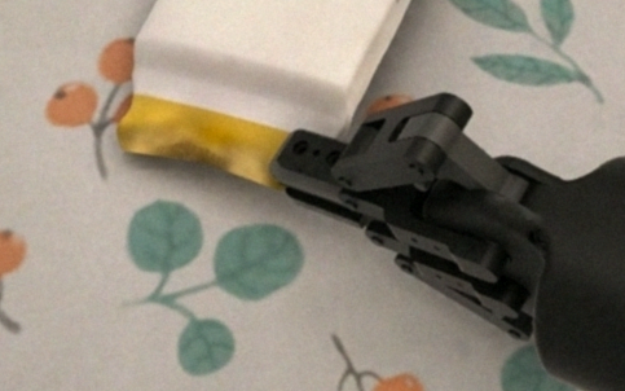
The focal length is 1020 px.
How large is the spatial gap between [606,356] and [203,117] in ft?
0.651

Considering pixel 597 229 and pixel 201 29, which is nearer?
pixel 597 229

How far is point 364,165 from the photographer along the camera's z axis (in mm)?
319

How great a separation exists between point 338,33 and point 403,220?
0.310 ft

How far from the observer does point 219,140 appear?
16.08 inches

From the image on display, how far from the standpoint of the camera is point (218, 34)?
410mm

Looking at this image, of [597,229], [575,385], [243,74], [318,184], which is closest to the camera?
[597,229]

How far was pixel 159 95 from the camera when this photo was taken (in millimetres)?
425

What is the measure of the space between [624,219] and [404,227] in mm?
78

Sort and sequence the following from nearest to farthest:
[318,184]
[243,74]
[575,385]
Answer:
[575,385], [318,184], [243,74]

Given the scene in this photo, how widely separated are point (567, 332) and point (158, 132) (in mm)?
199

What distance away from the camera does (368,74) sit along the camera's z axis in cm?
40.1

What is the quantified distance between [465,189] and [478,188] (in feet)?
0.051

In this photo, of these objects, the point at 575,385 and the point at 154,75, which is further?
the point at 154,75

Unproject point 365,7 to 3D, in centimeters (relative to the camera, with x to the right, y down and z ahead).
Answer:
(2.1, -7.4, 39.8)

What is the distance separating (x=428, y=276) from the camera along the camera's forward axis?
36.4cm

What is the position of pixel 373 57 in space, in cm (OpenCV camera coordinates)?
(2.4, -5.4, 40.0)

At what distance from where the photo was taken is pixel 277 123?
0.403m

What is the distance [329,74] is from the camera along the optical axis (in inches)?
15.32

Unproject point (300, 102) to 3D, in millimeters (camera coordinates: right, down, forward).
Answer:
(-5, -36, 401)

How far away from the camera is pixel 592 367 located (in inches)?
11.39

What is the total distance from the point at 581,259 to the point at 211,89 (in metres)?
0.187

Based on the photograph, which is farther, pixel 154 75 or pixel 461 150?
pixel 154 75
